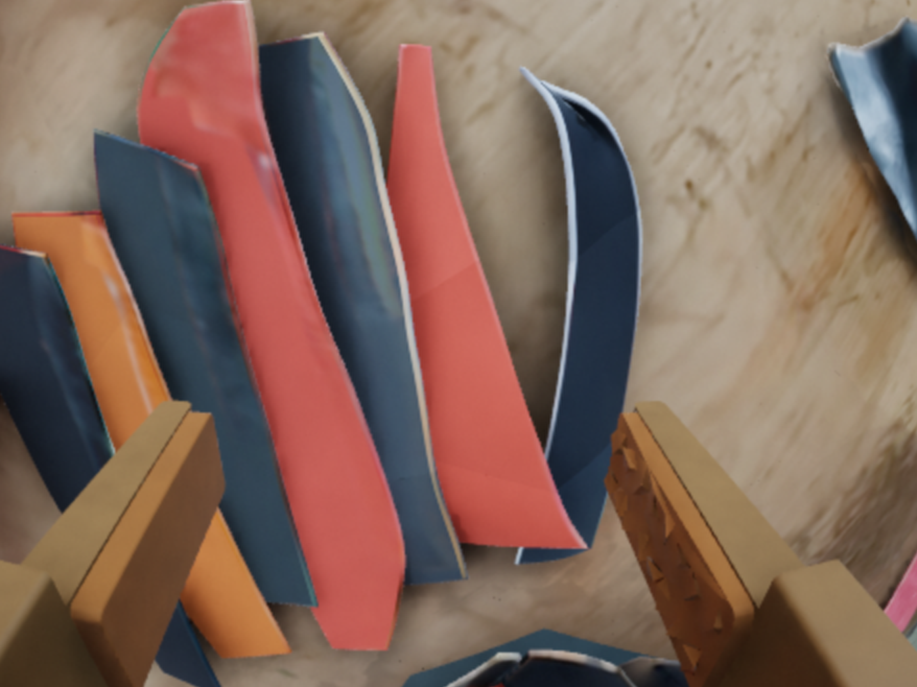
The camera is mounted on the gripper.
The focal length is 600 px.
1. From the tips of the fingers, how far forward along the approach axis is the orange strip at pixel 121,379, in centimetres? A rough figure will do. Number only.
7
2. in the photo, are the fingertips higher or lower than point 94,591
higher
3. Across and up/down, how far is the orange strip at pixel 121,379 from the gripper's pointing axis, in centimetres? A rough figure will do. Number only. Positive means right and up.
-8, -3
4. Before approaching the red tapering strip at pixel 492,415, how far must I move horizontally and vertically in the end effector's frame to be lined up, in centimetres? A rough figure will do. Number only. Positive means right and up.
+2, -3
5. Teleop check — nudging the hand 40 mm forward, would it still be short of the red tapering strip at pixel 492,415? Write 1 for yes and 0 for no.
1
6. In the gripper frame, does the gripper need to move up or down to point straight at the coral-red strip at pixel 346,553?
down
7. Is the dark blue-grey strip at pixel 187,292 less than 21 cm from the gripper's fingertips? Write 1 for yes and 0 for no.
1
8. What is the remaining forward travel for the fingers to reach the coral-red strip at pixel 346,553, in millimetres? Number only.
66
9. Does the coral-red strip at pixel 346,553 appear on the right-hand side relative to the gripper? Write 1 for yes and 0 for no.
0
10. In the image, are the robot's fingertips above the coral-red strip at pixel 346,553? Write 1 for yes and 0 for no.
1
